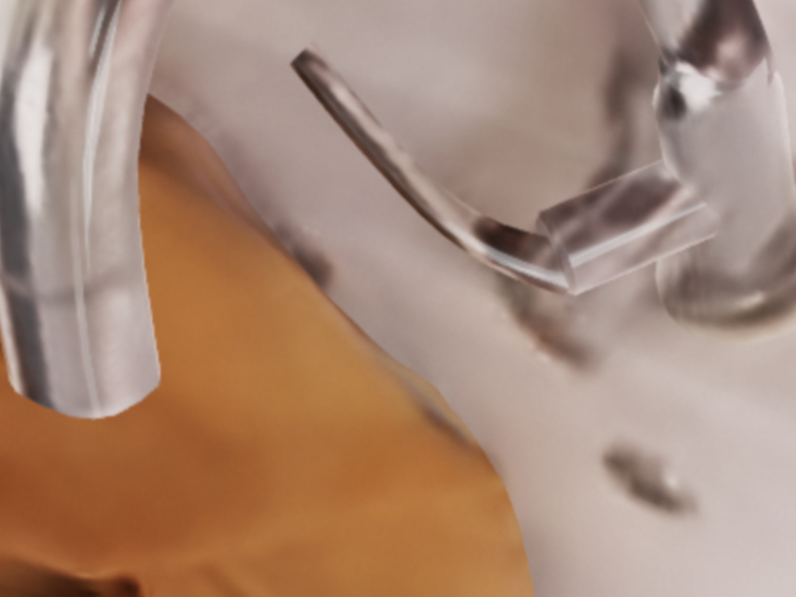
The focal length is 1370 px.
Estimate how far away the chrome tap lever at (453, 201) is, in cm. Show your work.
True size ~ 8.4 cm
Edges: (290, 64), (563, 294)
Apparent size = sqrt((563 - 290)**2 + (294 - 64)**2) = 357 px
Distance from the camera = focal length * true size / apparent size = 1370 * 8.4 / 357 = 32.2 cm
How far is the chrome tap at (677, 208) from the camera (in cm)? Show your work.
True size ~ 6.2 cm
Edges: (552, 245), (793, 175)
Apparent size = sqrt((793 - 552)**2 + (245 - 175)**2) = 251 px
Distance from the camera = focal length * true size / apparent size = 1370 * 6.2 / 251 = 33.8 cm
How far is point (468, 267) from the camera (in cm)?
40.3
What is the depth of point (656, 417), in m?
0.375
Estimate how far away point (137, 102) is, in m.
0.166
